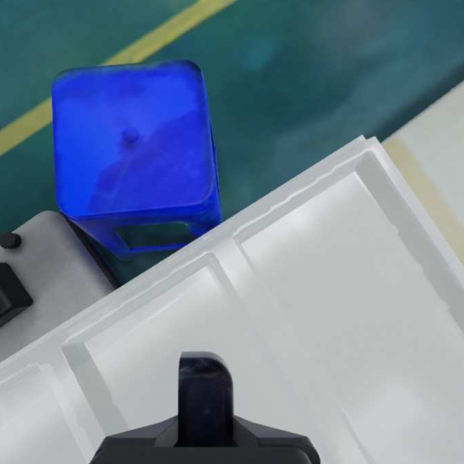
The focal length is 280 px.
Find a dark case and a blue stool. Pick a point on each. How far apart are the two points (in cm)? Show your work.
Dark case: pixel (213, 409), depth ~ 14.8 cm
Blue stool: pixel (143, 143), depth ~ 46.5 cm
Difference across the image ~ 26.5 cm
Depth difference = 46.5 - 14.8 = 31.7 cm
Total distance = sqrt(difference across the image**2 + depth difference**2) = sqrt(26.5**2 + 31.7**2) = 41.3 cm
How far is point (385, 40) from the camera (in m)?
1.013
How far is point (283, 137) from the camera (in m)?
0.970
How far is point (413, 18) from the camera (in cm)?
102.3
